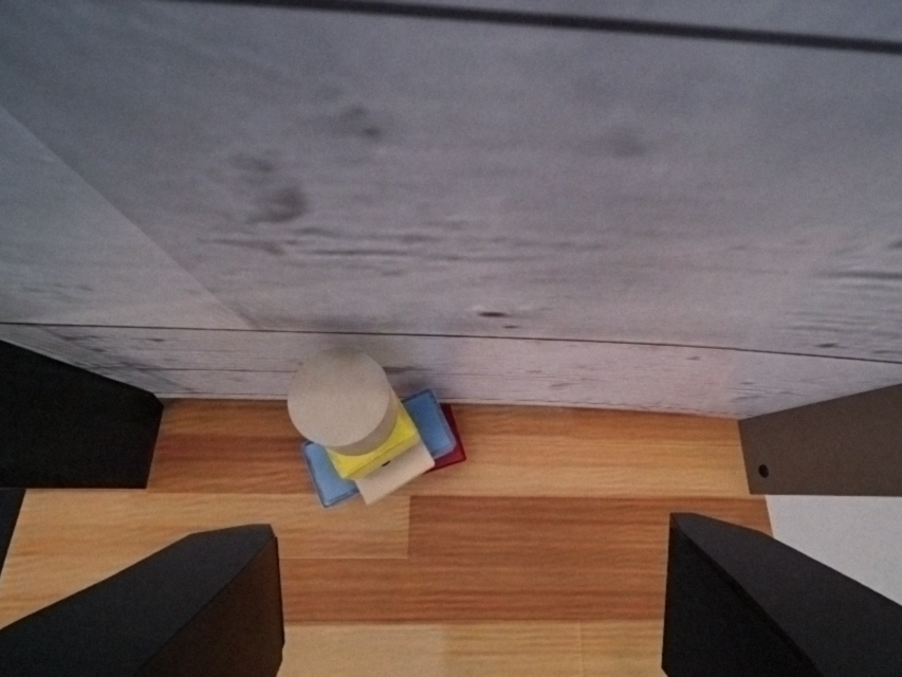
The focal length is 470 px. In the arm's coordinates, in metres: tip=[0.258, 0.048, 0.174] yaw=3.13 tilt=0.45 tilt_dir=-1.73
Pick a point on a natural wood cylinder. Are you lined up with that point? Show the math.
Natural wood cylinder: at (346, 397)
Spot straight below the gripper: (442, 514)
Error right in the image: about -0.030 m
Error up in the image: about 0.037 m
Image right, in the arm's axes = (cos(yaw), sin(yaw)) = (cos(3.13), sin(3.13)) = (-1.000, 0.012)
Image up, in the arm's axes = (-sin(yaw), cos(yaw)) = (-0.012, -1.000)
Move = error right * image right + error up * image up = -0.030 * (-1.000, 0.012) + 0.037 * (-0.012, -1.000) = (0.030, -0.037) m
Goal = tip + move = (0.258, 0.048) + (0.030, -0.037) = (0.288, 0.011) m
Distance to move = sqrt(0.030^2 + (-0.037)^2) = 0.048 m
Lined up (within 0.02 m)? 0.048 >= 0.02, so no
